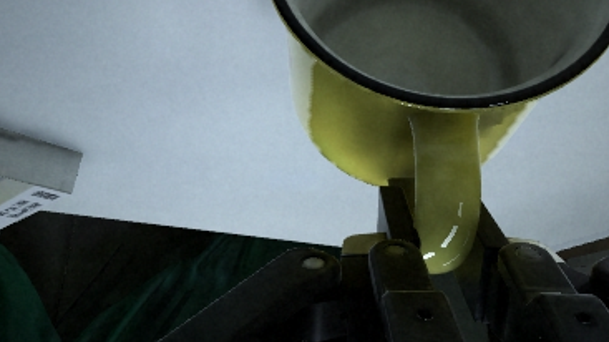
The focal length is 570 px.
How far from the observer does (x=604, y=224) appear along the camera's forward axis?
0.54 meters

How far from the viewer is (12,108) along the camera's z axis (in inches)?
13.74

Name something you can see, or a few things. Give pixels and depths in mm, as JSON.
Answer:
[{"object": "white book", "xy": [25, 170], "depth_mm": 380}]

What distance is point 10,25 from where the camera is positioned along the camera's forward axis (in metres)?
0.27

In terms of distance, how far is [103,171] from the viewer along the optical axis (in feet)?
1.46

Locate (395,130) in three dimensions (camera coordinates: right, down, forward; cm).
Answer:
(2.5, -1.1, 15.5)

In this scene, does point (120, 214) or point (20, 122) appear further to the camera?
point (120, 214)

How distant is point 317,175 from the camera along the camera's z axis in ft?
1.44

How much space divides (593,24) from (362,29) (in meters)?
0.10

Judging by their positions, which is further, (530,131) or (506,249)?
(530,131)

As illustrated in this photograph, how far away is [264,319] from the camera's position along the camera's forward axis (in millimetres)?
103

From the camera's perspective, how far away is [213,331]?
0.324 feet

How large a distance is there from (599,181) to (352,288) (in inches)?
15.07

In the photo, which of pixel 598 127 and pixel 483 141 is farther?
pixel 598 127

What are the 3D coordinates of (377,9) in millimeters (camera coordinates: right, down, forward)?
(30, -66, 227)

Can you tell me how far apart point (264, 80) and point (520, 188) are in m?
0.25

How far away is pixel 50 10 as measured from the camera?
0.26 m

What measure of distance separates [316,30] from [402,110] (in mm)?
89
